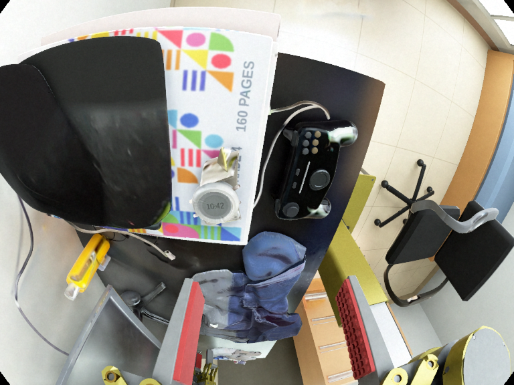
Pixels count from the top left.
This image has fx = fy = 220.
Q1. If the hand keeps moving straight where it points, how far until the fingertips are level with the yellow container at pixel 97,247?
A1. Roughly 5.4in ahead of the tips.

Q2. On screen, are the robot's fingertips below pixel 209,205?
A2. Yes.

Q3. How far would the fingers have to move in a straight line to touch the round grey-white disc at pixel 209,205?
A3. About 3.3in straight-line.

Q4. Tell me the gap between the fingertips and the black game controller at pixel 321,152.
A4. It measures 7.4in.

